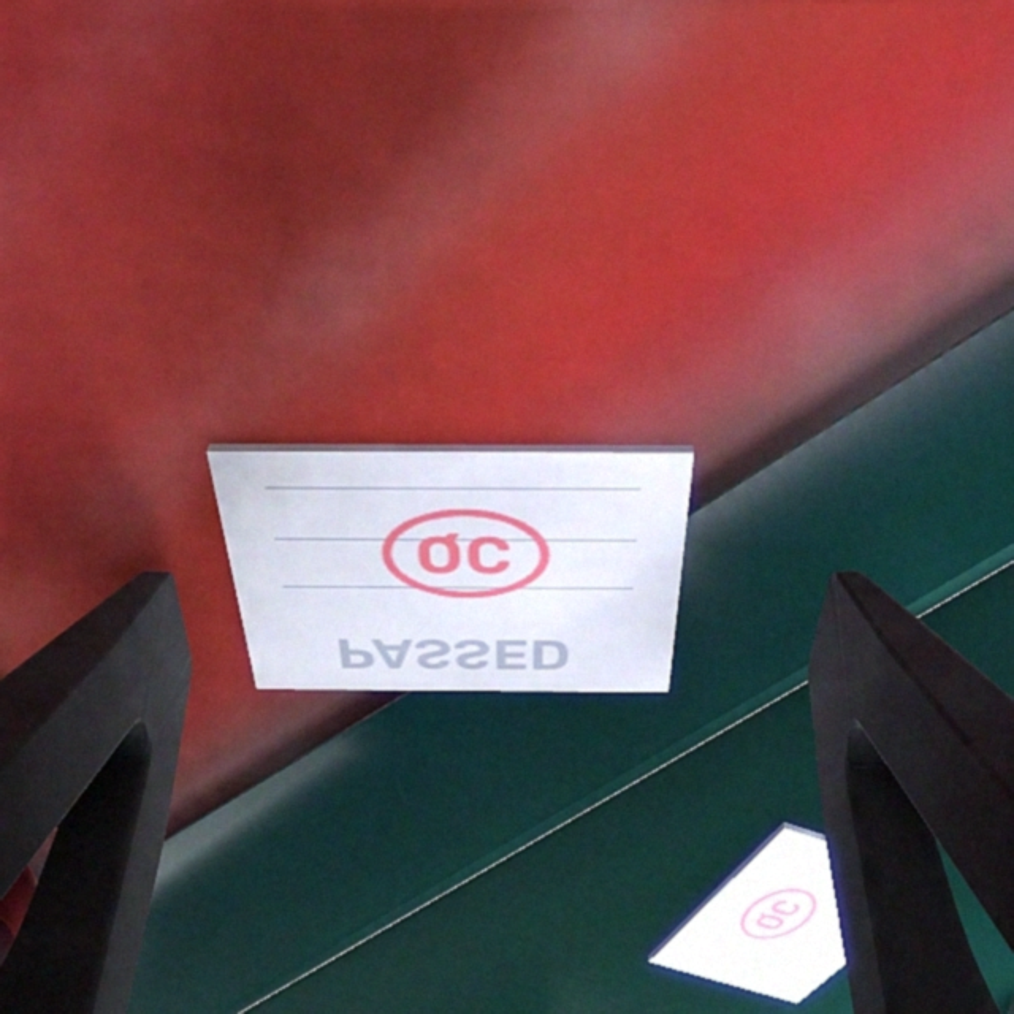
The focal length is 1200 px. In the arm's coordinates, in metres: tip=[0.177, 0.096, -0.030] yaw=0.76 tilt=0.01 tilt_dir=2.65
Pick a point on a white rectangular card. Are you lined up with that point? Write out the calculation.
White rectangular card: pixel (758, 941)
Where the gripper would land: (498, 591)
Offset right in the image ≈ 0.048 m
Offset up in the image ≈ -0.113 m
Image right, in the arm's axes = (cos(yaw), sin(yaw)) = (cos(0.76), sin(0.76)) = (0.725, 0.689)
Image up, in the arm's axes = (-sin(yaw), cos(yaw)) = (-0.689, 0.725)
Move = offset right × image right + offset up × image up = 0.048 × (0.725, 0.689) + (-0.113) × (-0.689, 0.725) = (0.113, -0.049) m
New position = tip + move = (0.177, 0.096) + (0.113, -0.049) = (0.290, 0.047) m
Length of the move = √(0.113² + (-0.049)²) = 0.123 m
Lined up (within 0.02 m)? 0.123 ≥ 0.02, so no
